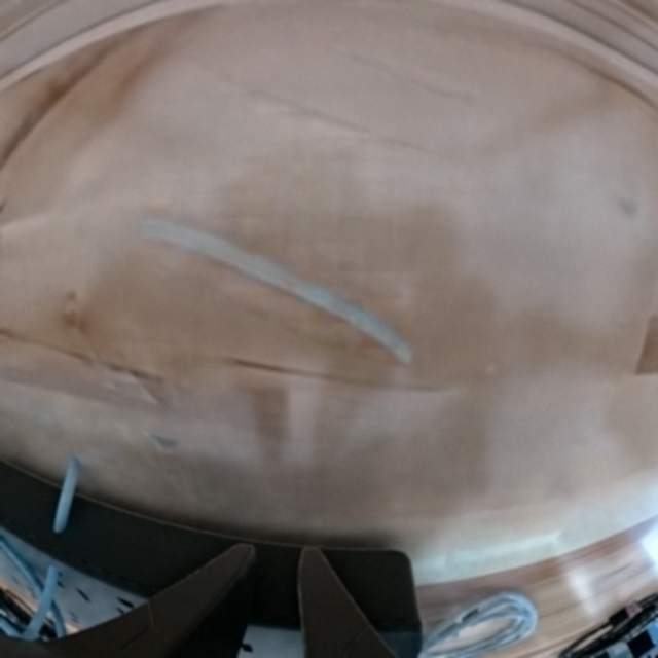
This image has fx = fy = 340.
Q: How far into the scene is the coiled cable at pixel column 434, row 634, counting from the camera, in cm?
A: 9.5 centimeters
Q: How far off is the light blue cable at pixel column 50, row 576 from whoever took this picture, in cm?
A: 6.1 centimeters
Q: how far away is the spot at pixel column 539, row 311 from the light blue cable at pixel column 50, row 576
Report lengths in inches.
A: 6.5 inches
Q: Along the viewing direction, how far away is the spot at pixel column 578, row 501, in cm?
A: 9.1 centimeters
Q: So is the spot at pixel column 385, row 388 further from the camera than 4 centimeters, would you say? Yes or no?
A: Yes
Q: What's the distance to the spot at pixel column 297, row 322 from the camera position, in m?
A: 0.071 meters
